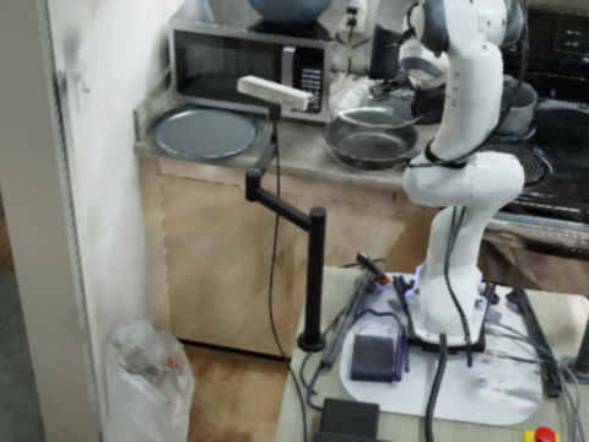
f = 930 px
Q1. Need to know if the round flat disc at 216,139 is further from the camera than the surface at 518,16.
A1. Yes

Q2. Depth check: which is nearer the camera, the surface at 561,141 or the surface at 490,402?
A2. The surface at 490,402

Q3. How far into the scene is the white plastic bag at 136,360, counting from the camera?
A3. 2.71 m

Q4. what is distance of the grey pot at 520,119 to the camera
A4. 2.59 m

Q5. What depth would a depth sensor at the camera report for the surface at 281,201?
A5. 1.96 m

